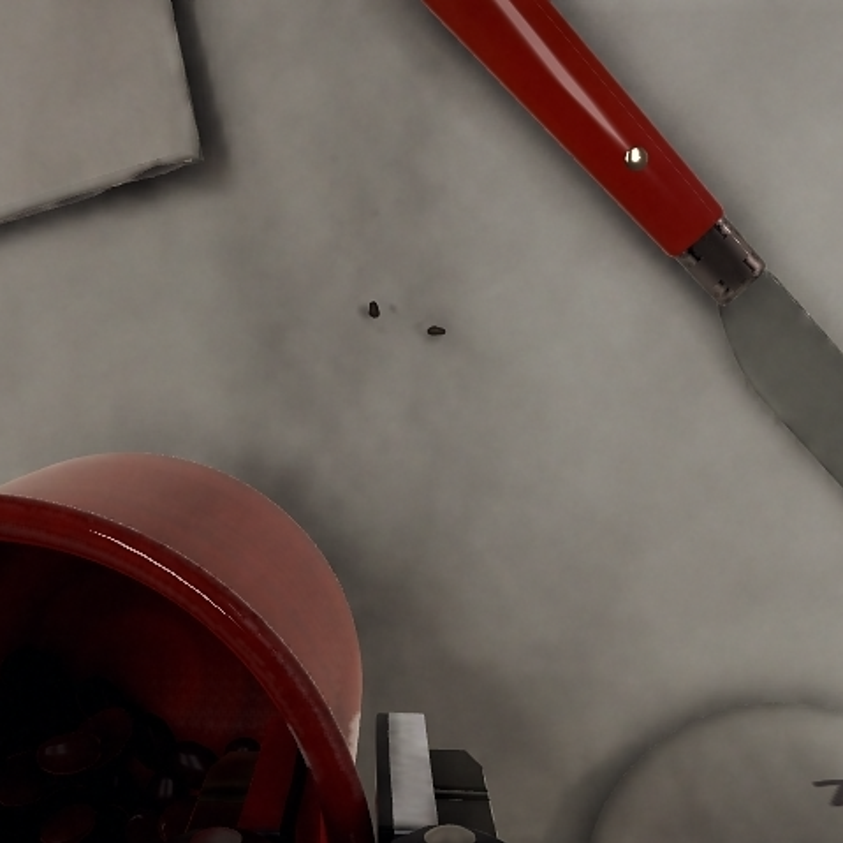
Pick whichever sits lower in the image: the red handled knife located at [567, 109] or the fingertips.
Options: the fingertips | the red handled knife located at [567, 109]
the fingertips
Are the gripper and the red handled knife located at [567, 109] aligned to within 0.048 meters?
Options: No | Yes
No
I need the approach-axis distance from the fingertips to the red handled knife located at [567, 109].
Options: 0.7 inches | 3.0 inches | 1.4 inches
3.0 inches
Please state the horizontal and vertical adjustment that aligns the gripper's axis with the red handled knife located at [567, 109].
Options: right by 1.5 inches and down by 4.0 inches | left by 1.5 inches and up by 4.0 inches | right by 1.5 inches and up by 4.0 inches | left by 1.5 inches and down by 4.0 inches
right by 1.5 inches and up by 4.0 inches
